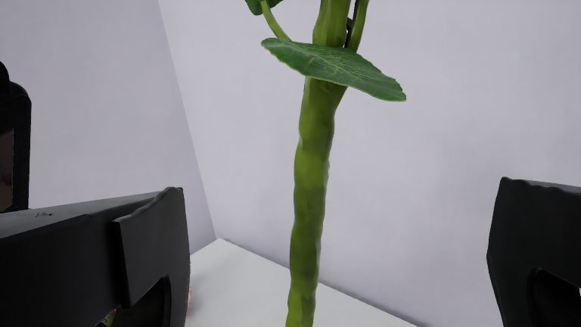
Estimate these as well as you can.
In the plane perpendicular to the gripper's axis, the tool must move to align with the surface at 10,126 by 6.6 cm left and 0.1 cm up.
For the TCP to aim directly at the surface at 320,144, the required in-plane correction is 0.3 cm left and 0.8 cm up.
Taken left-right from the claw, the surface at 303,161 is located 0.5 cm left.
